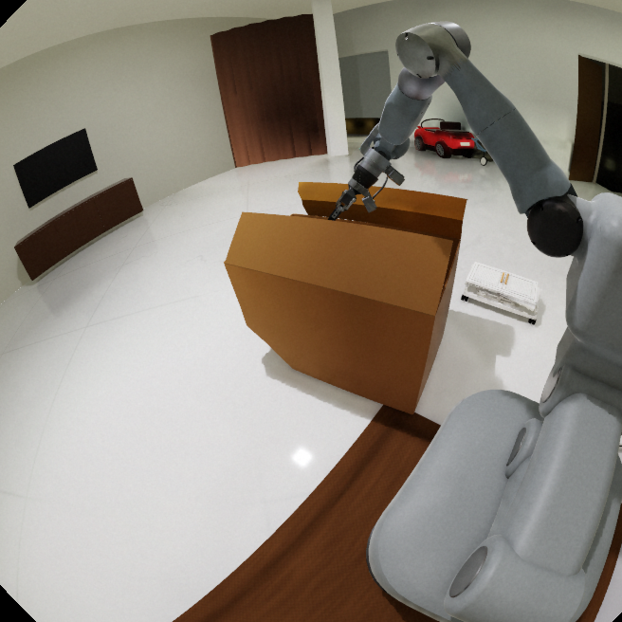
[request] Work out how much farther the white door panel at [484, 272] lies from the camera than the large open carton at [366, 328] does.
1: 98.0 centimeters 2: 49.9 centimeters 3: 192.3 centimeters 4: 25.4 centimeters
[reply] 2
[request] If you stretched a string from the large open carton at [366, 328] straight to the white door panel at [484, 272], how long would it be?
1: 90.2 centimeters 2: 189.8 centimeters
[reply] 1
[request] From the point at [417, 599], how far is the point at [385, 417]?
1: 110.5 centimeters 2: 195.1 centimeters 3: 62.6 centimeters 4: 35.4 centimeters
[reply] 3
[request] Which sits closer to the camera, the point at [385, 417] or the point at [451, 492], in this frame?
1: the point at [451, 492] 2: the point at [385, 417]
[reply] 1
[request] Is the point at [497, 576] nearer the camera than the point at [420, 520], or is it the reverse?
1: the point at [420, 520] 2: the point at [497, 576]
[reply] 2
